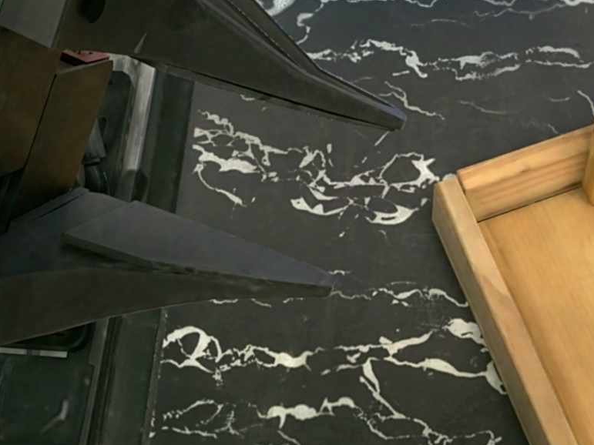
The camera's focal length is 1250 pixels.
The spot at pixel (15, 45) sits 0.271 m from the camera.
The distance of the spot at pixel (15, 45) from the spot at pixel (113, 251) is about 0.065 m.
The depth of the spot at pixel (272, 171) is 0.821 m.
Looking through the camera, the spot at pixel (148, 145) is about 0.848 m away.
